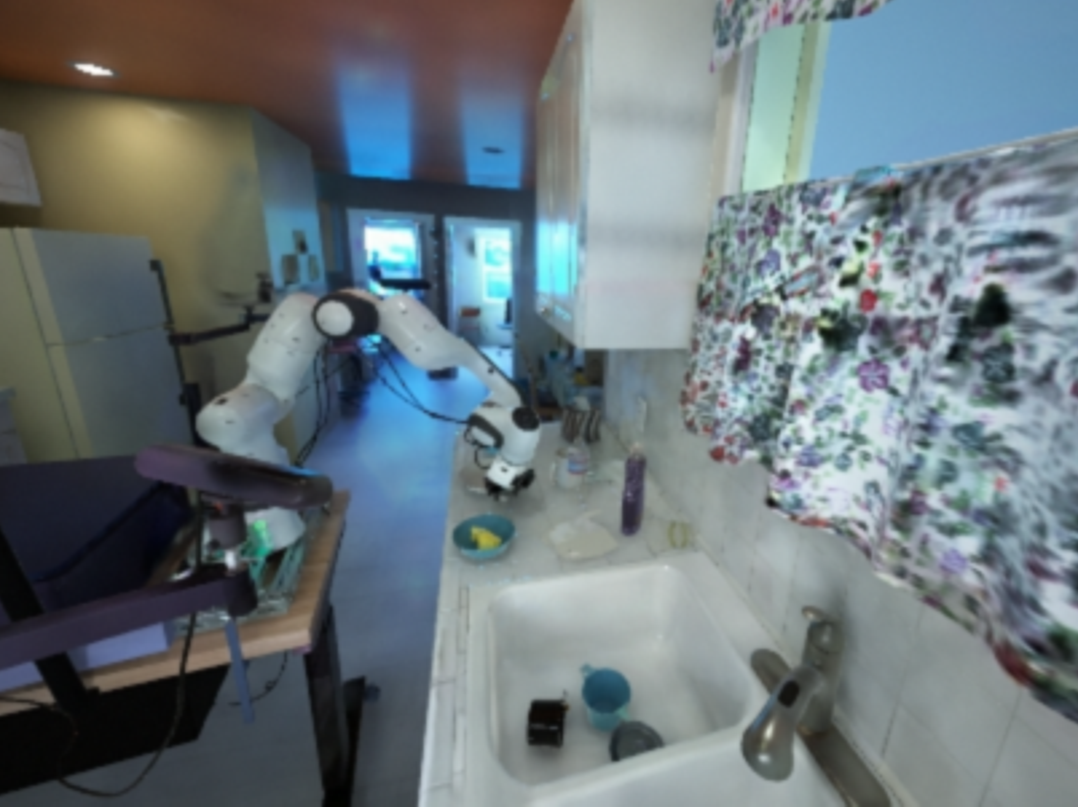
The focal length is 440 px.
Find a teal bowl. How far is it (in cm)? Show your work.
Pixel: (462, 534)
Edge pixels: (453, 536), (514, 536)
Span in pixels = 514 - 453 = 61 px
Actual span ≈ 14.7 cm
Distance = focal length · actual span / span in pixels = 440 · 14.7 / 61 = 106.0 cm
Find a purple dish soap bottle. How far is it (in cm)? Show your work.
Pixel: (628, 521)
Edge pixels: (631, 535), (637, 453)
Span in pixels = √((637 - 631)² + (535 - 453)²) = 82 px
Actual span ≈ 21.8 cm
Distance = focal length · actual span / span in pixels = 440 · 21.8 / 82 = 117.0 cm
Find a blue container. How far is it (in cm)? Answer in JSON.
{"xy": [615, 695], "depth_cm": 90.6}
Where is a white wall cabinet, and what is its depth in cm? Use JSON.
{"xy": [580, 17], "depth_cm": 90.0}
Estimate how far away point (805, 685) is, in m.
0.532
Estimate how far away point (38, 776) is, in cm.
92.7
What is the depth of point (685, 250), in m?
1.049
